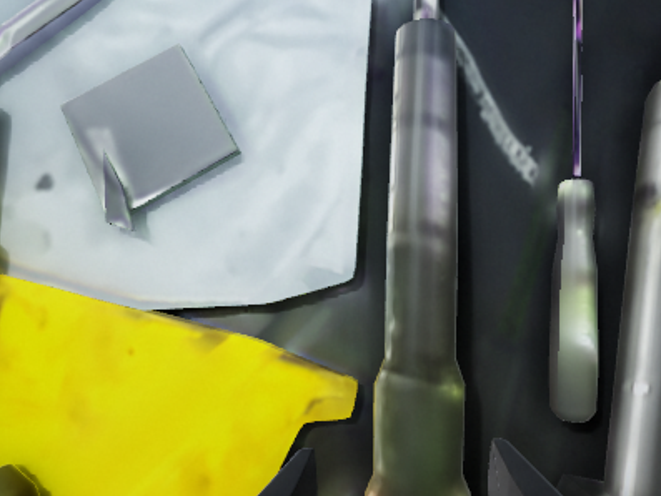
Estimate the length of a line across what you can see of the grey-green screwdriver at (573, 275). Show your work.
Actual span ~ 6.9 cm
Edges: (573, 179), (573, 422)
Span in pixels = 422 - 179 = 243 px
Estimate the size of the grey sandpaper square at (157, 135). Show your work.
Actual span ~ 4.2 cm
Edges: (88, 172), (214, 105)
Span in pixels = sqrt((214 - 88)**2 + (172 - 105)**2) = 143 px
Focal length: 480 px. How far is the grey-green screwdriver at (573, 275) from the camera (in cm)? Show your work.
Depth = focal length * actual span / span in pixels = 480 * 6.9 / 243 = 13.6 cm
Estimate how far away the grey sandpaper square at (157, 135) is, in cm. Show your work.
Depth = focal length * actual span / span in pixels = 480 * 4.2 / 143 = 14.1 cm
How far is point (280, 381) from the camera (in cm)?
14.1
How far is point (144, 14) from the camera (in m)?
0.149
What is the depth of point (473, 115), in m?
0.152
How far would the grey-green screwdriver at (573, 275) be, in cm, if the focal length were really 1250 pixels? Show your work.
Depth = focal length * actual span / span in pixels = 1250 * 6.9 / 243 = 35.5 cm
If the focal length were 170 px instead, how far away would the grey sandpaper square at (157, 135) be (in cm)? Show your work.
Depth = focal length * actual span / span in pixels = 170 * 4.2 / 143 = 5.0 cm
